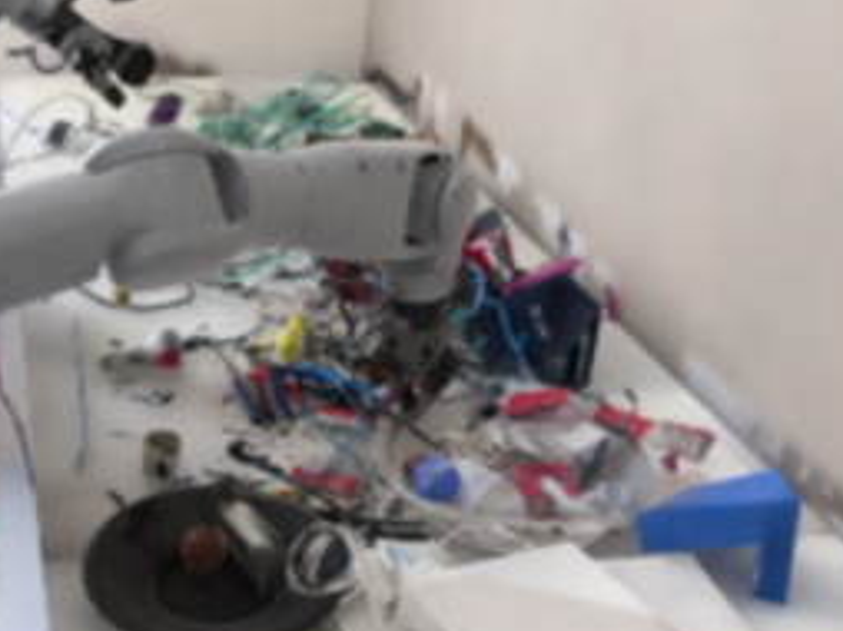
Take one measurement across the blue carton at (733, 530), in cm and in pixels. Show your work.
Physical size ≈ 14.7 cm
Edge pixels: (633, 516), (795, 539)
Size in the image = √((795 − 633)² + (539 − 516)²) = 164 px
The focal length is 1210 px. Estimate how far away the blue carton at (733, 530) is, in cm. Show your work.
Distance from the camera = focal length × physical size ÷ size in the image = 1210 × 14.7 ÷ 164 = 108.5 cm
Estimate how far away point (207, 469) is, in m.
1.299
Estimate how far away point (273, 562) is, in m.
1.086
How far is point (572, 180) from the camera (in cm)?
179.0
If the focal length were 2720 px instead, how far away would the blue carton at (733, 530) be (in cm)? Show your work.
Distance from the camera = focal length × physical size ÷ size in the image = 2720 × 14.7 ÷ 164 = 243.8 cm
